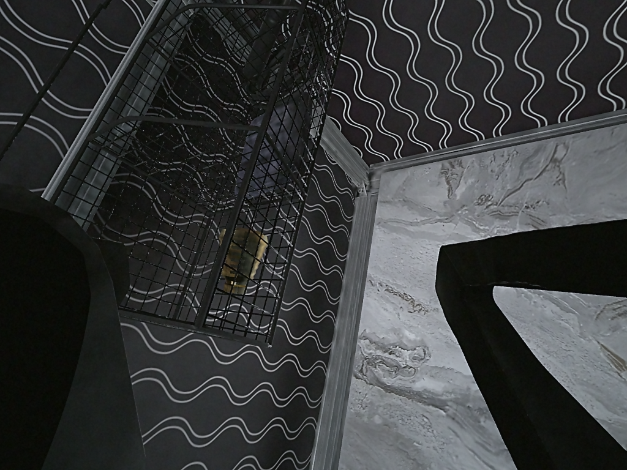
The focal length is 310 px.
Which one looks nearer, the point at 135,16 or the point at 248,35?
the point at 135,16

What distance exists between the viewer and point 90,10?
0.928 feet

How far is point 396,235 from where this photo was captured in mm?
505

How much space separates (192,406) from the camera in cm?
32.7

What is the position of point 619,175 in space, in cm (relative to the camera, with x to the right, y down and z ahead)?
(35.7, -6.9, 36.6)

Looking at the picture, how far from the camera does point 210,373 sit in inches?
13.66

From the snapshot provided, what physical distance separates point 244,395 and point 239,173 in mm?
267

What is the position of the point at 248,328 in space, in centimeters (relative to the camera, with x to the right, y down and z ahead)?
(-3.8, 5.4, 18.3)

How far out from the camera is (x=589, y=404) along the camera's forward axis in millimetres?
303

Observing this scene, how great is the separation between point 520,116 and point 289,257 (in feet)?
1.441

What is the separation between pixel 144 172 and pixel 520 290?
0.424 m

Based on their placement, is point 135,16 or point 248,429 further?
point 248,429

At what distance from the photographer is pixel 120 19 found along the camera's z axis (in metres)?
0.304

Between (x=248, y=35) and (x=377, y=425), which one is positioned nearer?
(x=248, y=35)

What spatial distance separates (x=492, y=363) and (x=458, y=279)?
0.071ft

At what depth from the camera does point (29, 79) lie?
242 mm

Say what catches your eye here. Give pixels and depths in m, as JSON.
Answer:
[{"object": "black wire basket", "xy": [305, 3], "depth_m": 0.231}]

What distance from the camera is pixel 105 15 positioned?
293 mm
